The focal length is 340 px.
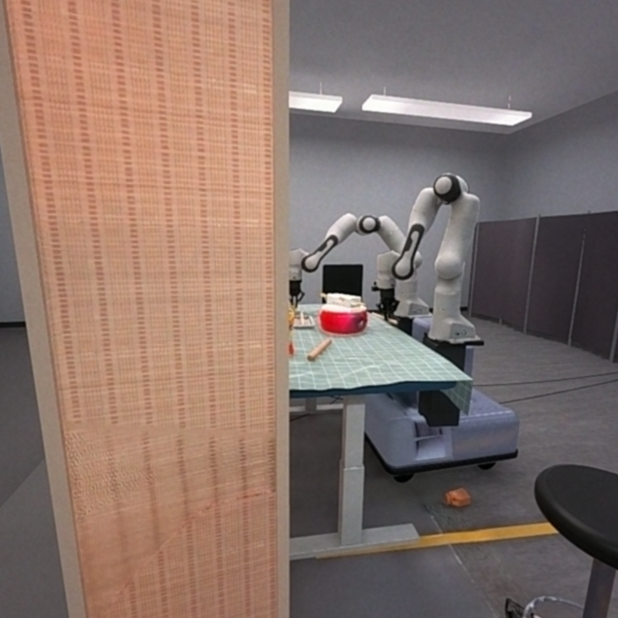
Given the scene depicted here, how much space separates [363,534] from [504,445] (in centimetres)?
85.1

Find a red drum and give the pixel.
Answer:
(347, 319)

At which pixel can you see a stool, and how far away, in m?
(617, 514), 0.752 m

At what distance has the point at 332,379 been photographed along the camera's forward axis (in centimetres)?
108.5

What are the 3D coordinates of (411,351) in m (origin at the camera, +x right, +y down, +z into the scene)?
(0.424, 0.173, 1.370)

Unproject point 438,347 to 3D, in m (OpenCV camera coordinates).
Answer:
(0.573, 0.167, 1.475)

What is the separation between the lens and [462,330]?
1.48 metres

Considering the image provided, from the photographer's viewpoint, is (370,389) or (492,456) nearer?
(370,389)

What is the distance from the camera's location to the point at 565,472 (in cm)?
89.1

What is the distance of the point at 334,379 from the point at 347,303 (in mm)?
586

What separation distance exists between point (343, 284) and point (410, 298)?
4.472 feet

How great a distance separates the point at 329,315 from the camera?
159.1 cm

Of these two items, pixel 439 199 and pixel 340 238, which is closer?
pixel 439 199

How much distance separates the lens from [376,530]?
1.38 m

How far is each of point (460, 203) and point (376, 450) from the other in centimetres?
122.9

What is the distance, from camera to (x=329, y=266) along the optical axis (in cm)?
319.4

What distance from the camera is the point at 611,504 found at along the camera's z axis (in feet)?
2.56

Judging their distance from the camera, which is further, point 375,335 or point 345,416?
point 375,335

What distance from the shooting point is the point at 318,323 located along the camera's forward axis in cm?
184.9
